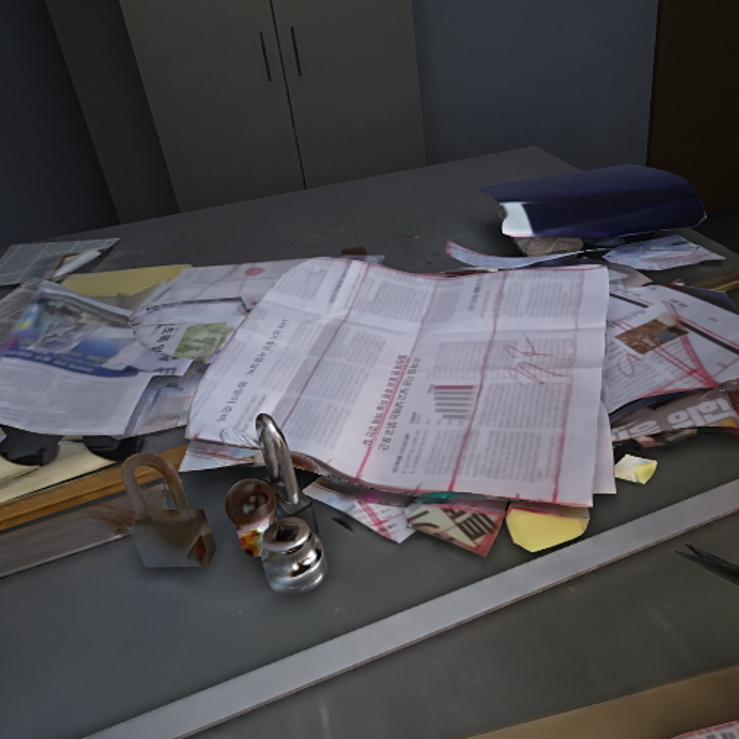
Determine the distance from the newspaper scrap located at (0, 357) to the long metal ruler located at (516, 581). approximately 61.3 cm
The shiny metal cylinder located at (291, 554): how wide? approximately 4.2 cm
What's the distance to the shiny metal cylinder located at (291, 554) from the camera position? approximately 47.1 cm
